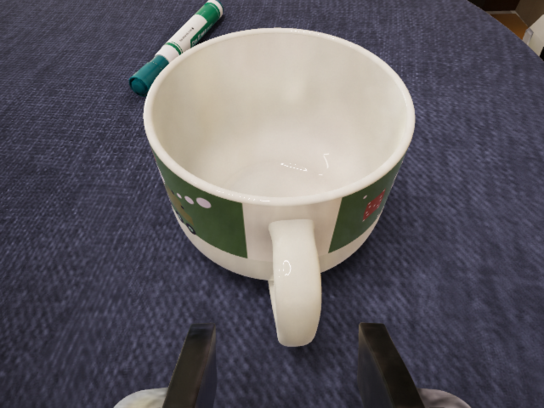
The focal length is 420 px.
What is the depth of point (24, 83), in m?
0.34
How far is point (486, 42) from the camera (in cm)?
37.7
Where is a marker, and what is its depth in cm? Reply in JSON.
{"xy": [215, 7], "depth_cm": 38.2}
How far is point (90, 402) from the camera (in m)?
0.19
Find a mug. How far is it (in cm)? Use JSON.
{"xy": [331, 150], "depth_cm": 26.1}
